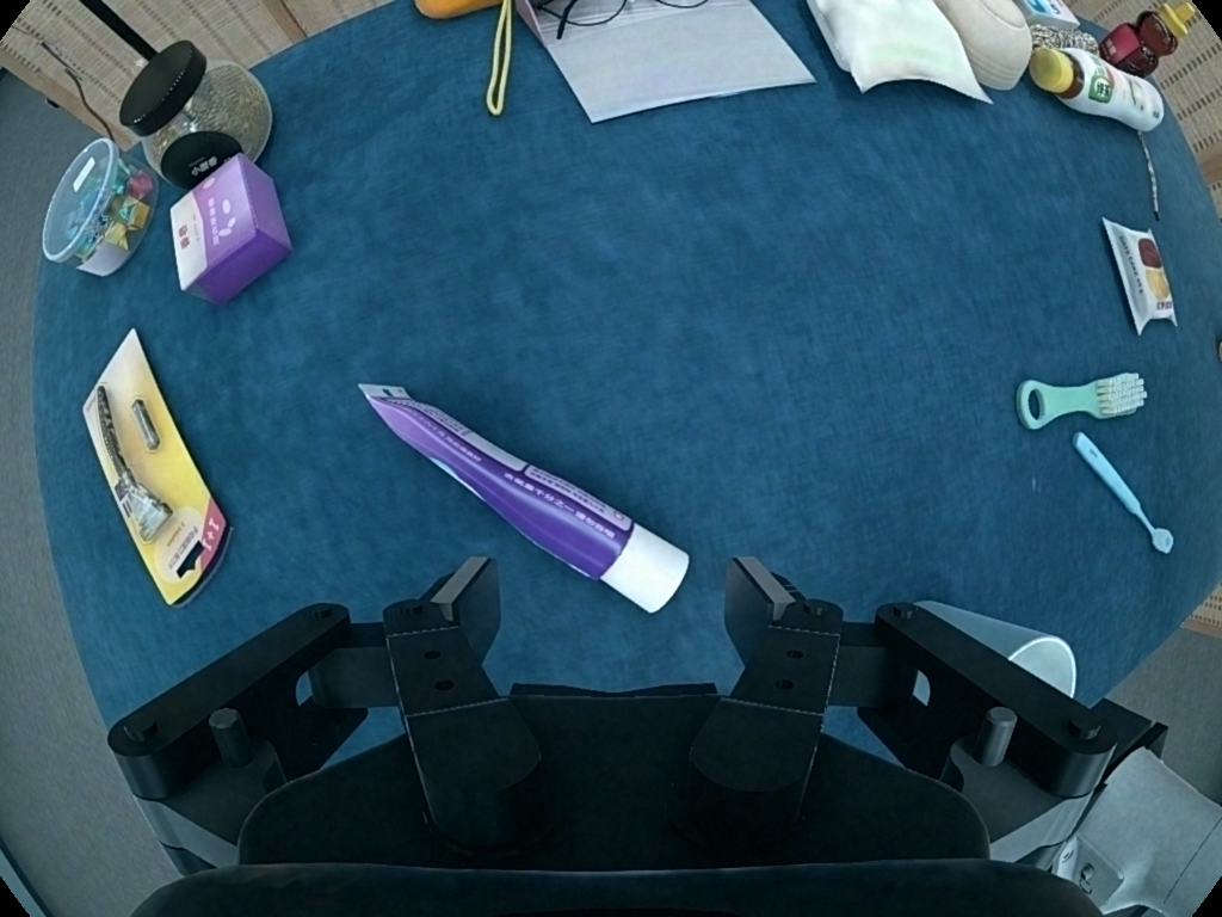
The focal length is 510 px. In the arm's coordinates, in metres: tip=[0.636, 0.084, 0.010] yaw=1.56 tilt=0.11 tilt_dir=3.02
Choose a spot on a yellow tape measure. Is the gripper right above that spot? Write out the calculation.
Yellow tape measure: pixel (430, 11)
Going straight down, the gripper lands at: (609, 543)
Offset right in the picture ≈ -0.126 m
Offset up in the picture ≈ 0.346 m
Picture right, in the arm's axes = (cos(yaw), sin(yaw)) = (cos(1.56), sin(1.56)) = (0.011, 1.000)
Picture up, in the arm's axes = (-sin(yaw), cos(yaw)) = (-1.000, 0.011)
Move = offset right × picture right + offset up × picture up = -0.126 × (0.011, 1.000) + 0.346 × (-1.000, 0.011) = (-0.347, -0.122) m
Target = tip + move = (0.636, 0.084) + (-0.347, -0.122) = (0.289, -0.038) m
Length of the move = √((-0.347)² + (-0.122)²) = 0.368 m
Lined up (within 0.02 m)? 0.368 ≥ 0.02, so no
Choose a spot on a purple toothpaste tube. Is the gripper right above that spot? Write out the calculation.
Purple toothpaste tube: pixel (520, 490)
Going straight down, the gripper lands at: (609, 543)
Offset right in the picture ≈ -0.038 m
Offset up in the picture ≈ 0.024 m
Picture right, in the arm's axes = (cos(yaw), sin(yaw)) = (cos(1.56), sin(1.56)) = (0.011, 1.000)
Picture up, in the arm's axes = (-sin(yaw), cos(yaw)) = (-1.000, 0.011)
Move = offset right × picture right + offset up × picture up = -0.038 × (0.011, 1.000) + 0.024 × (-1.000, 0.011) = (-0.024, -0.038) m
Target = tip + move = (0.636, 0.084) + (-0.024, -0.038) = (0.612, 0.046) m
Length of the move = √((-0.024)² + (-0.038)²) = 0.045 m
Lined up (within 0.02 m)? 0.045 ≥ 0.02, so no
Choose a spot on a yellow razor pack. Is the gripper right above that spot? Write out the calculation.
Yellow razor pack: pixel (148, 436)
Going straight down, the gripper lands at: (609, 543)
Offset right in the picture ≈ -0.302 m
Offset up in the picture ≈ 0.051 m
Picture right, in the arm's axes = (cos(yaw), sin(yaw)) = (cos(1.56), sin(1.56)) = (0.011, 1.000)
Picture up, in the arm's axes = (-sin(yaw), cos(yaw)) = (-1.000, 0.011)
Move = offset right × picture right + offset up × picture up = -0.302 × (0.011, 1.000) + 0.051 × (-1.000, 0.011) = (-0.054, -0.301) m
Target = tip + move = (0.636, 0.084) + (-0.054, -0.301) = (0.582, -0.217) m
Length of the move = √((-0.054)² + (-0.301)²) = 0.306 m
Lined up (within 0.02 m)? 0.306 ≥ 0.02, so no
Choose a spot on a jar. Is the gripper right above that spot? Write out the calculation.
Jar: pixel (234, 96)
Going straight down, the gripper lands at: (609, 543)
Offset right in the picture ≈ -0.230 m
Offset up in the picture ≈ 0.257 m
Picture right, in the arm's axes = (cos(yaw), sin(yaw)) = (cos(1.56), sin(1.56)) = (0.011, 1.000)
Picture up, in the arm's axes = (-sin(yaw), cos(yaw)) = (-1.000, 0.011)
Move = offset right × picture right + offset up × picture up = -0.230 × (0.011, 1.000) + 0.257 × (-1.000, 0.011) = (-0.260, -0.227) m
Target = tip + move = (0.636, 0.084) + (-0.260, -0.227) = (0.376, -0.143) m
Length of the move = √((-0.260)² + (-0.227)²) = 0.345 m
Lined up (within 0.02 m)? 0.345 ≥ 0.02, so no
